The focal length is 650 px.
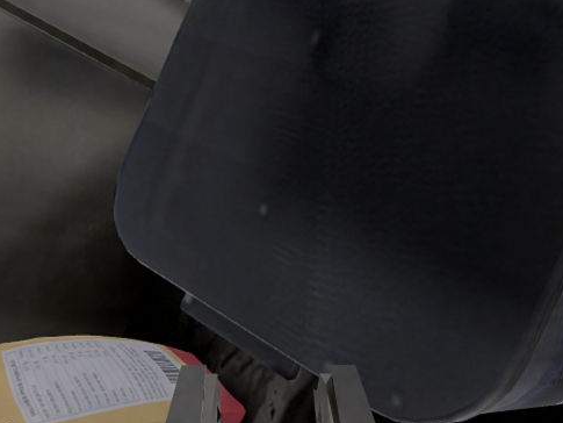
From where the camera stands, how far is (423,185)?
176mm

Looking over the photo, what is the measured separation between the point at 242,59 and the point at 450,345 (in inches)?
4.60

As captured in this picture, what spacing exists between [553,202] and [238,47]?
11.7 centimetres

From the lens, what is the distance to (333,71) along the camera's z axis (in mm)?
200

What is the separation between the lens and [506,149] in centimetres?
16.6

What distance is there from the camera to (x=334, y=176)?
0.192 metres

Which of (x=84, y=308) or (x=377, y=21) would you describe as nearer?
(x=377, y=21)

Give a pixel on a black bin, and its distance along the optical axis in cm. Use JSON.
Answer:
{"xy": [420, 229], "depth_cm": 17.4}

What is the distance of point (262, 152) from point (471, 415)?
0.098m

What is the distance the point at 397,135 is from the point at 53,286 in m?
0.321

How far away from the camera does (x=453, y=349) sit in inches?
6.38

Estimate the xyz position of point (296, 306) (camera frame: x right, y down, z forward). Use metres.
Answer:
(0.004, 0.027, 0.189)

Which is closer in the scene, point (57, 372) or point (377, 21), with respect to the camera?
point (377, 21)

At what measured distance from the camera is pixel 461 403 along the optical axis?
0.521 feet

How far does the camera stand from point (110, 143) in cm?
43.0

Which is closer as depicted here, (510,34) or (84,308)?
(510,34)

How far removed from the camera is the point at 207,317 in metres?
0.210

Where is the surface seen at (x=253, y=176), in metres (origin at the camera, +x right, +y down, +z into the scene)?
(-0.009, -0.011, 0.208)
